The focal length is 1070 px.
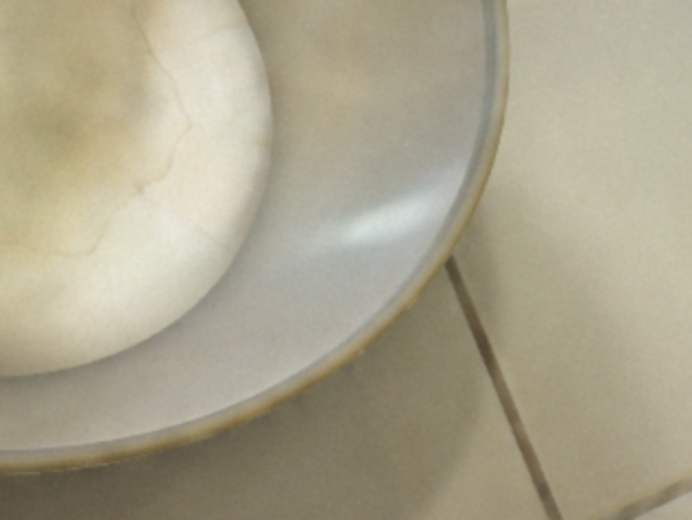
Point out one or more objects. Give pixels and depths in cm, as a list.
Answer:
- bowl [398, 171]: 15.5 cm

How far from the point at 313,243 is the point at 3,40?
5.6cm

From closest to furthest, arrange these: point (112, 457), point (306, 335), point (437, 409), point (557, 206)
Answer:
point (112, 457), point (306, 335), point (437, 409), point (557, 206)

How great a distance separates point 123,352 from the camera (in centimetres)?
15.3

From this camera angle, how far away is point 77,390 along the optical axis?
0.142m

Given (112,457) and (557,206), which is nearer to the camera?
(112,457)

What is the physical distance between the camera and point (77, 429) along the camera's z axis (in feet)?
0.416

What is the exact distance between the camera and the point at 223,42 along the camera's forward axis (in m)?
0.179

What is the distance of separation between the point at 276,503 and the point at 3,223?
62 millimetres

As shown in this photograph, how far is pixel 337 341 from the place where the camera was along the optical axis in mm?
127

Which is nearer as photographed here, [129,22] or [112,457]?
[112,457]

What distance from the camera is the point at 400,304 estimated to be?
0.126m

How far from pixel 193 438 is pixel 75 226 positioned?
0.184 ft

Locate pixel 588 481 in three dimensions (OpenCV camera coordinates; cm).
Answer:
(4.6, 4.2, 19.8)

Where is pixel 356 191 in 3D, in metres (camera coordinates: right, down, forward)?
(0.002, -0.010, 0.160)

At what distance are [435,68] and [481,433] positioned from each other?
0.071 m

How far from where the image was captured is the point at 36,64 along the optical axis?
6.50 inches

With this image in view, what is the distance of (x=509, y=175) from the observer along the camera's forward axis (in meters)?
0.216
